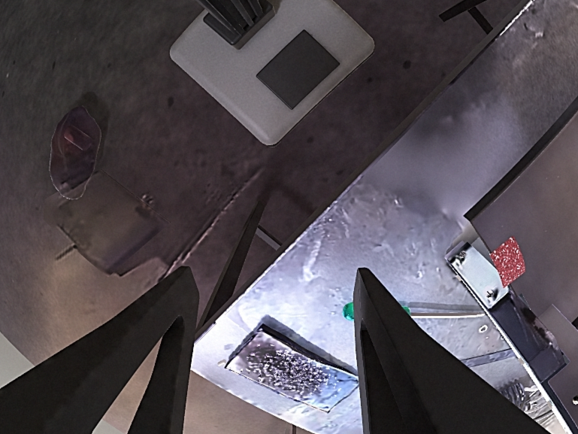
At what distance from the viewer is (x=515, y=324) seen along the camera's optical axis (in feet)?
0.68

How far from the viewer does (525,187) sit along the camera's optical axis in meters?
0.19

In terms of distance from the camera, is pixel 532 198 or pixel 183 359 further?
pixel 532 198

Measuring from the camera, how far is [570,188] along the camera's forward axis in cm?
18.4

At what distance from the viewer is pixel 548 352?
0.17m

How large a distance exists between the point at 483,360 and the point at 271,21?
0.98 m

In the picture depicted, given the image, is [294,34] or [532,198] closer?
[532,198]

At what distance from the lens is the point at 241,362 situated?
16.82 inches

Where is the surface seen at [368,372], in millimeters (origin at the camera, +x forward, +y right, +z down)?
(72, 21, 41)

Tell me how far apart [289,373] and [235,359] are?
8.6cm

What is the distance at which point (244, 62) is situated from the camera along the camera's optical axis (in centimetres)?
82.3

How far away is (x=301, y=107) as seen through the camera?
2.840 feet

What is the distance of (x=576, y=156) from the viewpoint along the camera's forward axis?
174 mm

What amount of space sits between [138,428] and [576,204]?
329 mm

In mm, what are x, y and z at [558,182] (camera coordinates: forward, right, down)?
(184, 220, -30)

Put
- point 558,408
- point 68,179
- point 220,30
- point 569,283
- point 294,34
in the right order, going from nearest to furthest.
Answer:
point 558,408, point 569,283, point 220,30, point 294,34, point 68,179

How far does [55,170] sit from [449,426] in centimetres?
145.5
